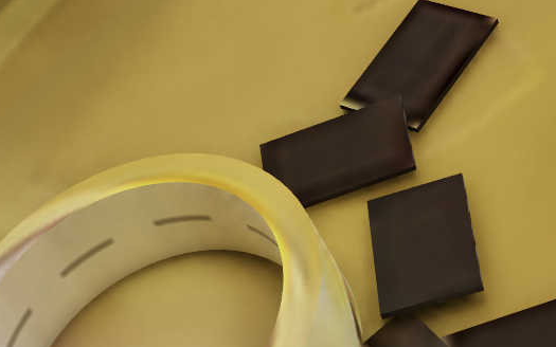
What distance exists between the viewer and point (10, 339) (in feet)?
1.351

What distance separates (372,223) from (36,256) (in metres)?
0.076

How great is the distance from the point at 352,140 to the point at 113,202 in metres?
0.059

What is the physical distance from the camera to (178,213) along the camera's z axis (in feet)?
1.363

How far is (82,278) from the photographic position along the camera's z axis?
0.424m

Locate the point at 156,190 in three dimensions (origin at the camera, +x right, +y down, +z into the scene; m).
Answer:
(-0.027, 0.004, 0.410)

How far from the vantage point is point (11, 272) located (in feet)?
1.342

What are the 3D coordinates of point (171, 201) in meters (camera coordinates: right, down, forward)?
(-0.024, 0.006, 0.412)

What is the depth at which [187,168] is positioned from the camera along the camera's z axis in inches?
16.03

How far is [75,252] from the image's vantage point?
419mm

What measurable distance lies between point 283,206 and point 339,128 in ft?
0.160

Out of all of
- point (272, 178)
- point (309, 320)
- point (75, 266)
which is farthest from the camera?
point (75, 266)

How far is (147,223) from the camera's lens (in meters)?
0.419

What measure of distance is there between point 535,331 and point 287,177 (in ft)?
0.260

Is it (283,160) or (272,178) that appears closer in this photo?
(272,178)

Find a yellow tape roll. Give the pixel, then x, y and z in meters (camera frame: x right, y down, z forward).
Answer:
(12, 288), at (-0.060, 0.026, 0.410)

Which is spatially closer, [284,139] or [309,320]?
[309,320]

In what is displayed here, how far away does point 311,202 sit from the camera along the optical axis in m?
0.423
